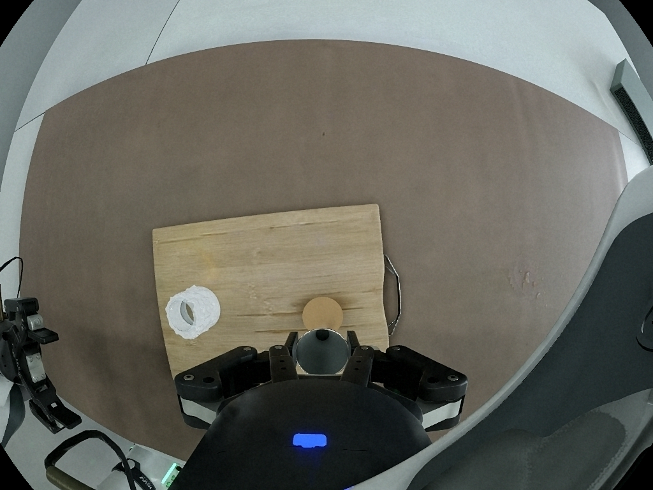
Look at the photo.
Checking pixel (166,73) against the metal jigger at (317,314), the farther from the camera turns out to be pixel (166,73).
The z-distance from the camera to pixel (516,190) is 33.4 cm.
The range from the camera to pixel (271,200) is 34.5 cm.
